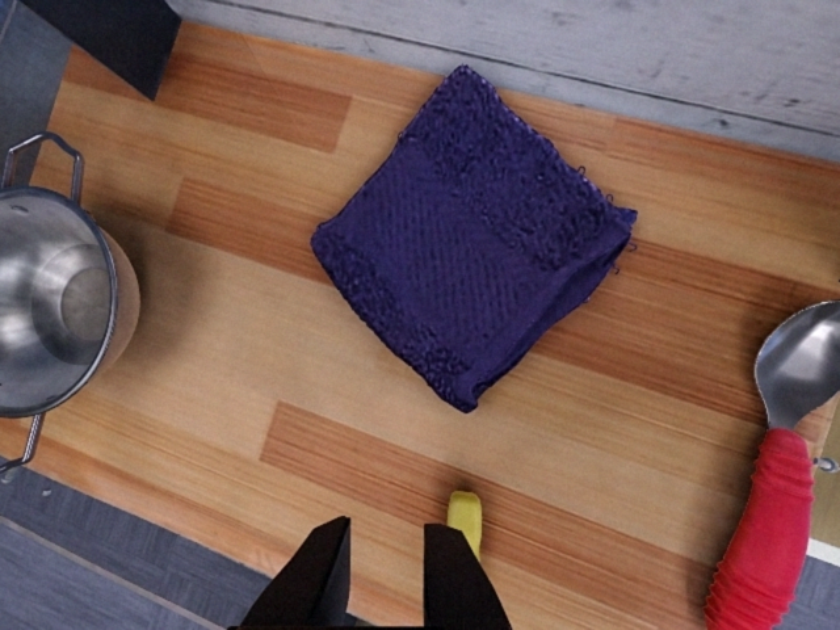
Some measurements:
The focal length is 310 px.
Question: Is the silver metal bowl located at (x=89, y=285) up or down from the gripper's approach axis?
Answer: up

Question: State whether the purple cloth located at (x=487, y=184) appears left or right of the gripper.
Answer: right

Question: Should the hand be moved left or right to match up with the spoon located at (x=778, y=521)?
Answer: right

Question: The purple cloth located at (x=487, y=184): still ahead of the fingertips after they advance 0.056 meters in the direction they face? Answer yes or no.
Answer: no

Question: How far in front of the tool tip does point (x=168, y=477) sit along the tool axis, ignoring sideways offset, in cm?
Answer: about 5.8 centimeters

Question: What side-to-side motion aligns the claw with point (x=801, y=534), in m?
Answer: right by 0.144 meters

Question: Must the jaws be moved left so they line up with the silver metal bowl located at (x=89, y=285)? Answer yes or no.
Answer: yes

